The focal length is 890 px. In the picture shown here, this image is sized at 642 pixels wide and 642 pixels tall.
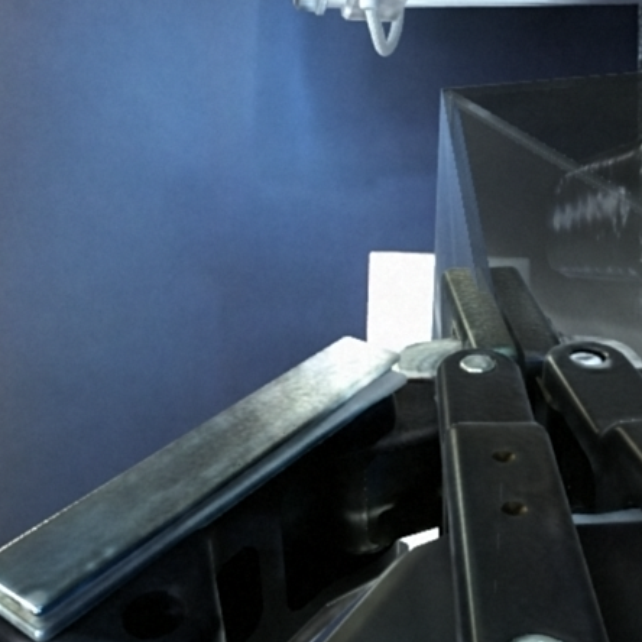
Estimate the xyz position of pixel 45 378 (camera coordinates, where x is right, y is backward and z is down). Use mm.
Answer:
(-184, -607, 37)

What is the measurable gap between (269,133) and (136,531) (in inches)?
21.33

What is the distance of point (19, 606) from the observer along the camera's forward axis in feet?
0.281

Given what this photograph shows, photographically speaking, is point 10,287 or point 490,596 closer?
point 490,596

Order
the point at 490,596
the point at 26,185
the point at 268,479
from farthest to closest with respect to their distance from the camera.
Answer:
the point at 26,185 > the point at 268,479 > the point at 490,596

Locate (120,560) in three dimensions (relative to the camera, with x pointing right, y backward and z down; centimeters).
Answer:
(-1.9, -8.9, 2.3)

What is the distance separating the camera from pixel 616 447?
0.103m

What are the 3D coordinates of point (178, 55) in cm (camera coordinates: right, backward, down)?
(-9.9, -60.5, -18.4)

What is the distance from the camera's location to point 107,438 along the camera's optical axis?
0.611m

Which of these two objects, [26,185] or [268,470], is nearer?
[268,470]

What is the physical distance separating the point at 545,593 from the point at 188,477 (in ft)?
0.129

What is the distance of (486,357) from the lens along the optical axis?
0.127m

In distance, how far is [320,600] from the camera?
120mm

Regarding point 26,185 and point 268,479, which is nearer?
point 268,479

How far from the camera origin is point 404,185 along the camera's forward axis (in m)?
0.619

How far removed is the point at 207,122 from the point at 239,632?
532mm

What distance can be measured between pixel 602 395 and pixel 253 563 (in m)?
0.049

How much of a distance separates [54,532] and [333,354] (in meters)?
0.045

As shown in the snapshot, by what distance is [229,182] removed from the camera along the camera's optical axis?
611 mm

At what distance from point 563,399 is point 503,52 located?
54.9cm

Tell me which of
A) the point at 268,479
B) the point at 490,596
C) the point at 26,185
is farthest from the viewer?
the point at 26,185

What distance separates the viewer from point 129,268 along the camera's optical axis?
608mm

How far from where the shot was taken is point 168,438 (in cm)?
61.4
